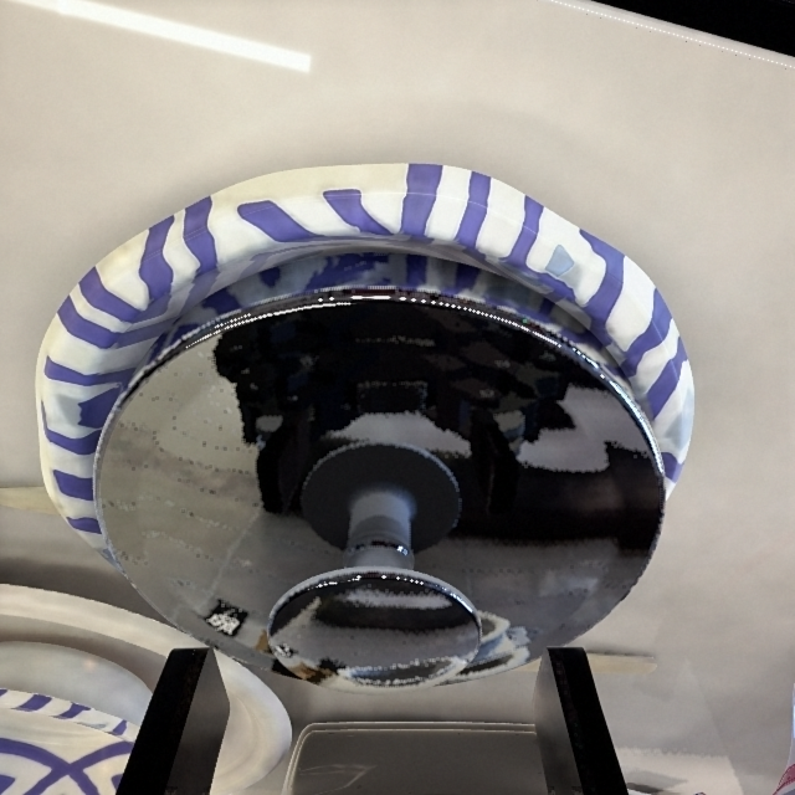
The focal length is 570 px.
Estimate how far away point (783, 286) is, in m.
0.146
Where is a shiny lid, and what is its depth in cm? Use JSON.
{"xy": [507, 457], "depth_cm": 11.2}
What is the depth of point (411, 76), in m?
0.116
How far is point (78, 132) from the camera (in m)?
0.122
